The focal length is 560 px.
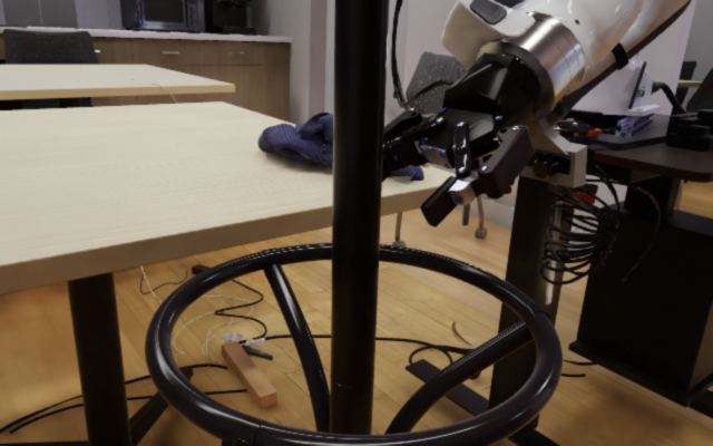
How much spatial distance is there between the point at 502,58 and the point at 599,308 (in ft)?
3.854

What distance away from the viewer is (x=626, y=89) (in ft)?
3.305

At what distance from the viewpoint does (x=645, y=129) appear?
1.055m

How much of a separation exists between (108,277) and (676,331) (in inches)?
49.54

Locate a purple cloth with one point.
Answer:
(306,141)

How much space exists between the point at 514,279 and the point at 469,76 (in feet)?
2.457

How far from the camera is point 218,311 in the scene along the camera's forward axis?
183.9cm

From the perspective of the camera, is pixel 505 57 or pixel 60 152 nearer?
pixel 505 57

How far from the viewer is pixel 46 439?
4.119 ft

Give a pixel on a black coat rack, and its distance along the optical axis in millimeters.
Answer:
[361,109], 390 millimeters

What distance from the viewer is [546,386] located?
1.217ft

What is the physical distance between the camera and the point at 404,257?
0.593 m

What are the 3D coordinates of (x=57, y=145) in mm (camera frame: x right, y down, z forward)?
(-496, -128, 921)

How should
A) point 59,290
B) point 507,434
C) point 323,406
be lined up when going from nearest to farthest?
point 507,434 → point 323,406 → point 59,290

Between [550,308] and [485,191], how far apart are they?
77.4 centimetres

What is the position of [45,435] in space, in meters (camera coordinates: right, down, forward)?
(-0.711, 0.484, 1.269)

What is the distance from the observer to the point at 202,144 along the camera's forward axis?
98.4cm

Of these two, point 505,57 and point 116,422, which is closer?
point 505,57

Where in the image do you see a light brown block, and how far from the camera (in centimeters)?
(263, 398), 138.7 centimeters

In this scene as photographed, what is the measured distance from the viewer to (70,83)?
1817 millimetres
